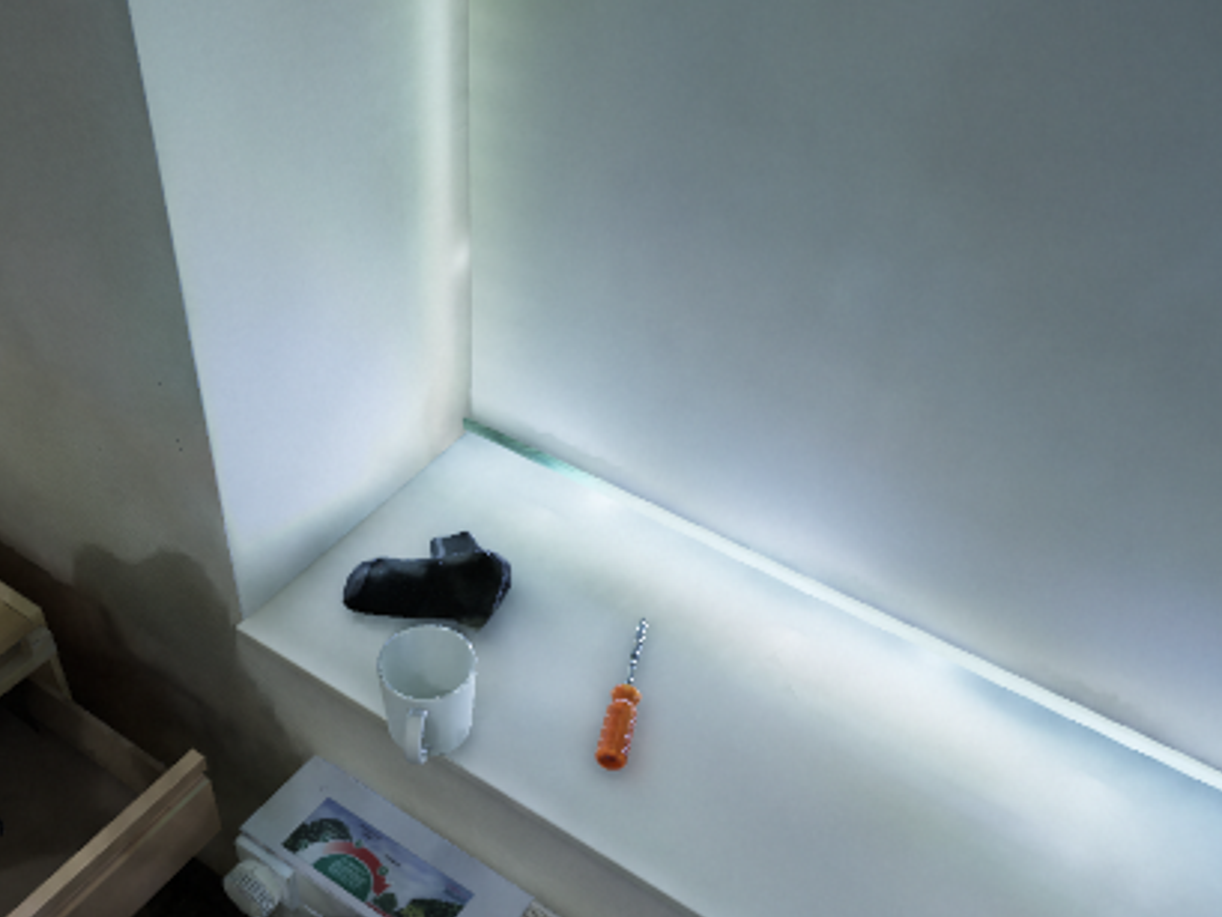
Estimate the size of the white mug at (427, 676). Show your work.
Real span ≈ 12.0 cm
Edge pixels: (418, 627), (443, 752)
Span in pixels = sqrt((443 - 418)^2 + (752 - 627)^2) = 127 px
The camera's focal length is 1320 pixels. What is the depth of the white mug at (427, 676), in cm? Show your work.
Distance from the camera = focal length * real span / span in pixels = 1320 * 12.0 / 127 = 124.7 cm
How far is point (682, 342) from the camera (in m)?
1.306
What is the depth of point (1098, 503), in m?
1.123
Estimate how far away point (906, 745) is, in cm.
128.3
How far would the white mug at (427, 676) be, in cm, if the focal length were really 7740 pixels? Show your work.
Distance from the camera = focal length * real span / span in pixels = 7740 * 12.0 / 127 = 731.3 cm
